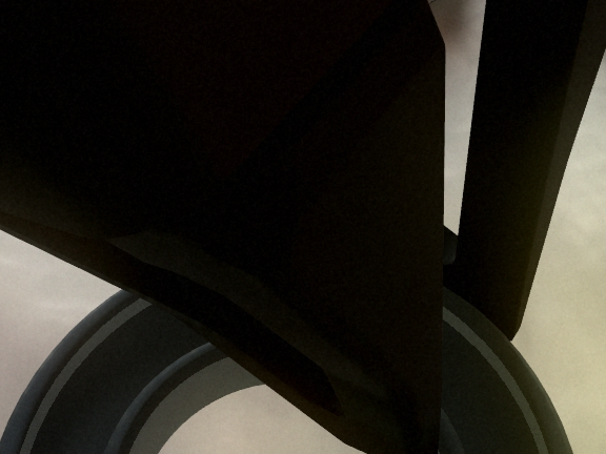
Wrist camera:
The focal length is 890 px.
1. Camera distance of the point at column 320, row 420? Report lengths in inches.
4.6 inches.
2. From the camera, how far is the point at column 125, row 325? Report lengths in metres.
0.126 metres.
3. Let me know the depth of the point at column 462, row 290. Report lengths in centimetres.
12.3 centimetres.
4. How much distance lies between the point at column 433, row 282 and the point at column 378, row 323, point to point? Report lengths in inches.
0.4 inches.
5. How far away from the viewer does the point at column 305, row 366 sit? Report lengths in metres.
0.110 metres.
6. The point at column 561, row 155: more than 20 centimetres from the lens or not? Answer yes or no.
No.
